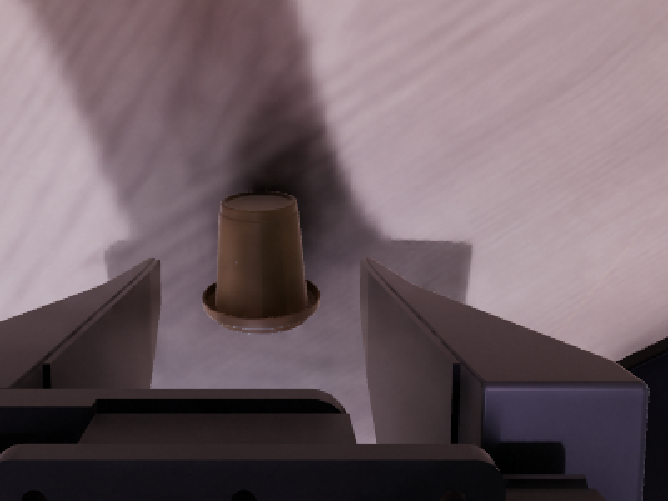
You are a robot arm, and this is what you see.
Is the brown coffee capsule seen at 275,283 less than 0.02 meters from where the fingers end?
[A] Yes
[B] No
[A]
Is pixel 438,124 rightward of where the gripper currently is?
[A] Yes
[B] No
[A]
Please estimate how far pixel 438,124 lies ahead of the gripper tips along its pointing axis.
17 millimeters
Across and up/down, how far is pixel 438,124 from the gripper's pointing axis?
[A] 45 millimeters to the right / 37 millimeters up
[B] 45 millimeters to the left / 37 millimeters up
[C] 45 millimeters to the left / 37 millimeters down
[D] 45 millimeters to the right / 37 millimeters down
[A]
